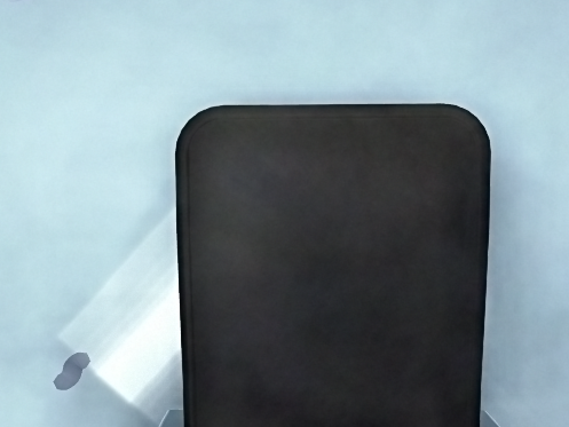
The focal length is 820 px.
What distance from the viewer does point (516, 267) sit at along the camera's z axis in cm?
16.3

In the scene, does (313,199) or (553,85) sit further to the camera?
(553,85)

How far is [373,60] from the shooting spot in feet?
0.53

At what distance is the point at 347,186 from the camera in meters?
0.13

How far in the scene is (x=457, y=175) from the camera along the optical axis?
13.0 cm

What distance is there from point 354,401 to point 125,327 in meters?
0.05

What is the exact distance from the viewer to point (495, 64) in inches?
6.40

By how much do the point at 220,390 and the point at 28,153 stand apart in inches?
2.58

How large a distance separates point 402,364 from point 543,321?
46 mm

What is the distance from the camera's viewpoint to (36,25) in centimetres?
16.3

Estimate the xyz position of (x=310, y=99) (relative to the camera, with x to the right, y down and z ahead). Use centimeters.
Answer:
(0.5, -2.3, 16.3)

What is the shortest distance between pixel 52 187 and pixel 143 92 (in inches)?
1.03

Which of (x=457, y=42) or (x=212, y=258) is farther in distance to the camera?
(x=457, y=42)

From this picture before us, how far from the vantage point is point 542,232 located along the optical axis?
16.3 centimetres

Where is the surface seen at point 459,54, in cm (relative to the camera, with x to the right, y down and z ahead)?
(3.5, -3.2, 16.2)

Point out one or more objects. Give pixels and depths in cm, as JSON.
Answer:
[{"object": "black rounded block", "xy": [354, 397], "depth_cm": 13.1}]

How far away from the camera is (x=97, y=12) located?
0.16 metres
